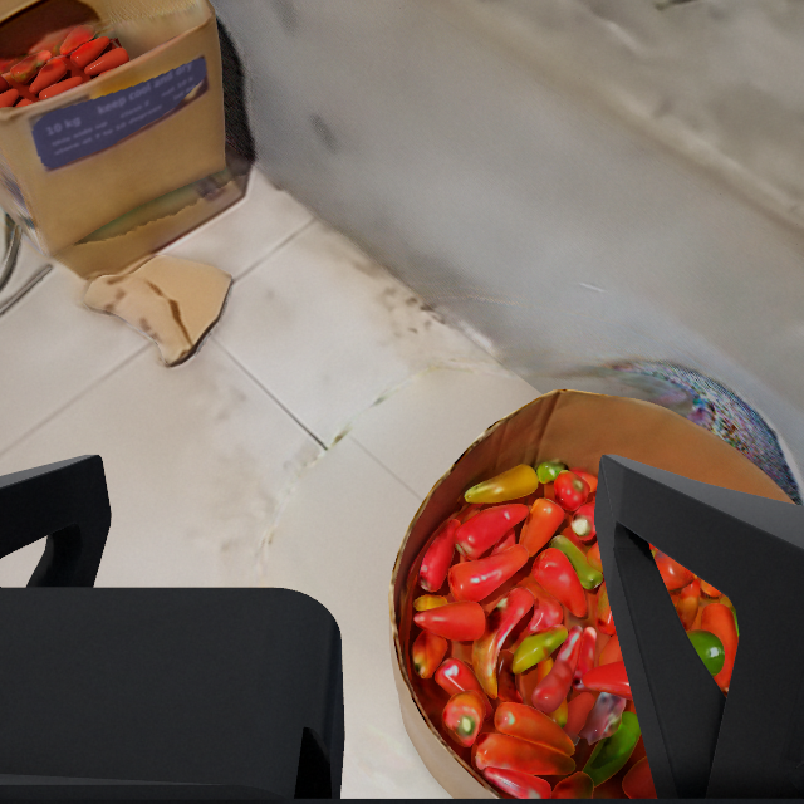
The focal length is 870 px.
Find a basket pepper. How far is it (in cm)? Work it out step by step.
Location: (488, 655)
Edges: (479, 682), (516, 588)
Span in the image = sqrt((516 - 479)**2 + (682 - 588)**2) = 101 px
Real span ~ 9.3 cm
Distance = focal length * real span / span in the image = 870 * 9.3 / 101 = 80.1 cm
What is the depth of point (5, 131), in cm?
97.5
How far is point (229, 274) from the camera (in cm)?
121.2
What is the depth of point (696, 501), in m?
0.11
